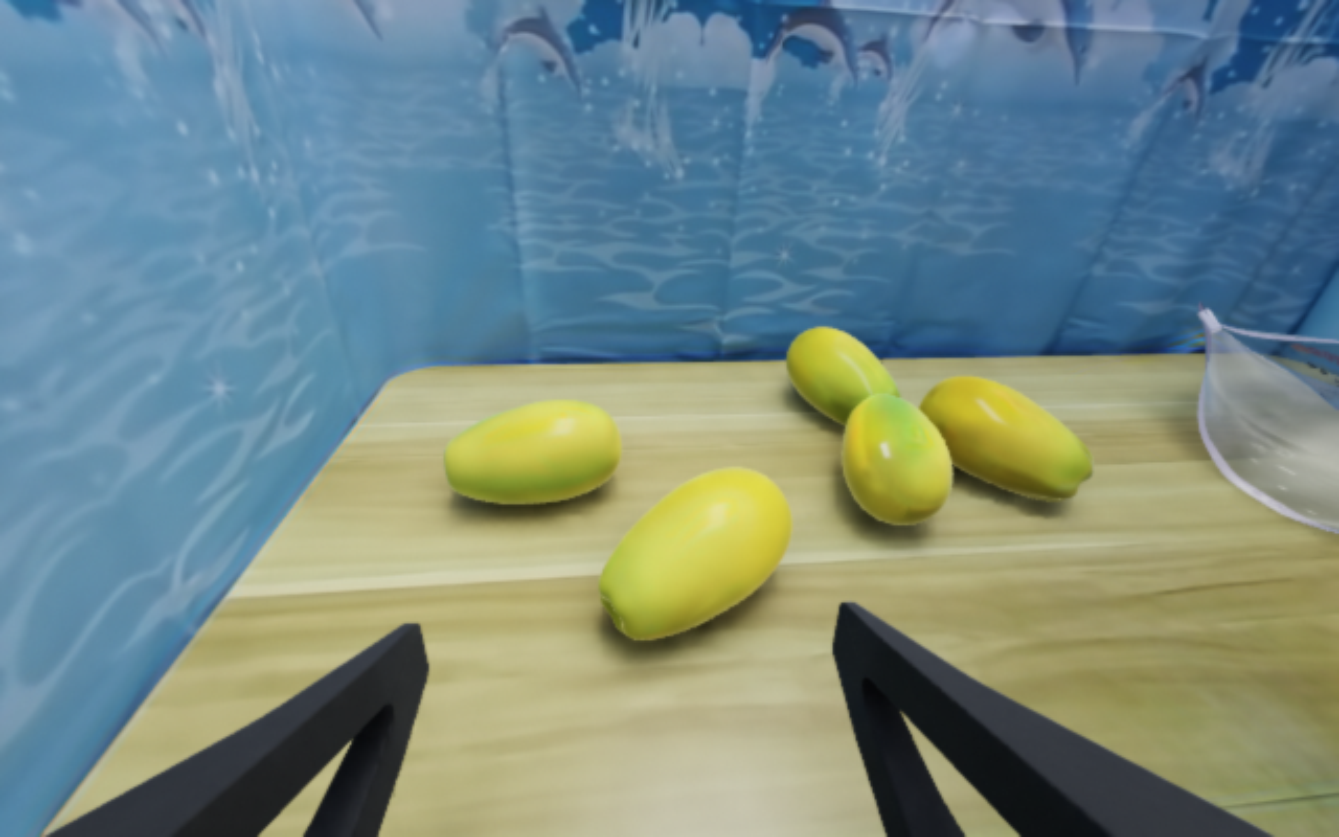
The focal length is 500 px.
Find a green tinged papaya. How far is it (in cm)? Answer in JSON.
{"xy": [904, 492], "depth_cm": 29.9}
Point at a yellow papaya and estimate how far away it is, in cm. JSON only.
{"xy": [710, 566], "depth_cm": 23.7}
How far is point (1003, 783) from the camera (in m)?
0.062
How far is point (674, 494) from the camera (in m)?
0.265
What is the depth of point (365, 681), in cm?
8.4
